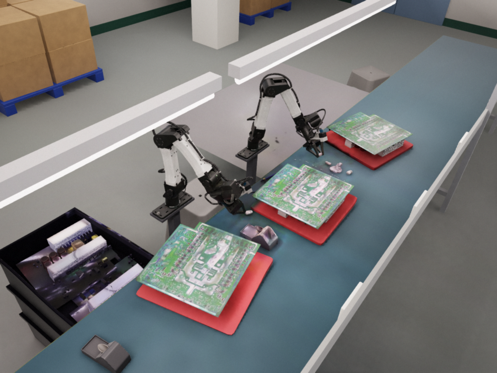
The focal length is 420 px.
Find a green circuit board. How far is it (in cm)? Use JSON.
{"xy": [207, 284], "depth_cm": 152.8}
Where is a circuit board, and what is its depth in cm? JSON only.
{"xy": [365, 128], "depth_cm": 242.7}
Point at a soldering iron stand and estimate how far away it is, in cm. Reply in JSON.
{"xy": [263, 237], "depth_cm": 175.5}
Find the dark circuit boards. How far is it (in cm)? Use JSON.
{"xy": [79, 251], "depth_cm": 191.2}
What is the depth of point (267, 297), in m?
1.597
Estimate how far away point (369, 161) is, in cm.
229.8
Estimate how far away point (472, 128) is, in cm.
245.4
